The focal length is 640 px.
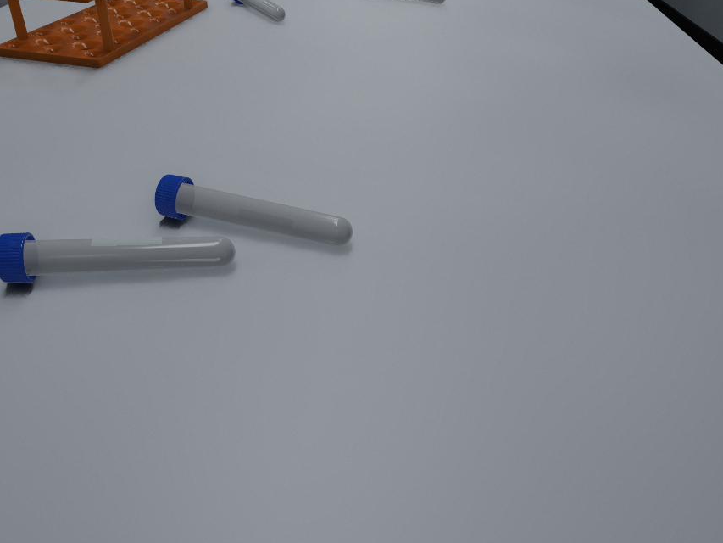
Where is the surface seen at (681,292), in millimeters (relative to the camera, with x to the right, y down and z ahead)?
(145, 10, 294)

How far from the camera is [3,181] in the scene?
0.351m

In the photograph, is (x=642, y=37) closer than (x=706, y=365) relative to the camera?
No

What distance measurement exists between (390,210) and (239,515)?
19.3 cm

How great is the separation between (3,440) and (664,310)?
0.266 m

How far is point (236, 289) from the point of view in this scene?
0.921 feet

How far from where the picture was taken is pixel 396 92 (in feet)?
1.605

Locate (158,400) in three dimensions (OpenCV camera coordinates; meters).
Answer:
(-0.073, 0.047, 0.226)

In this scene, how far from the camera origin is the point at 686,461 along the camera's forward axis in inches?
8.51

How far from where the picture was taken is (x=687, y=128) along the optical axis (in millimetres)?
452

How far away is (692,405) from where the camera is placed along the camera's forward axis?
237 millimetres

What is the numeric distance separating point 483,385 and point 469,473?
0.041m

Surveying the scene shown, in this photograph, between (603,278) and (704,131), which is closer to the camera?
(603,278)

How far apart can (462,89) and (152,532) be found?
1.338 feet

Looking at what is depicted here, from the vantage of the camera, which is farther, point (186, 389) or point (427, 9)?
point (427, 9)

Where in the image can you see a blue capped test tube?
[185, 256]

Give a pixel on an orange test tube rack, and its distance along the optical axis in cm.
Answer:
[91, 44], 54.0 cm

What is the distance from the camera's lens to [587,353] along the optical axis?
0.258 metres

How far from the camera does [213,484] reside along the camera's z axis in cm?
19.9
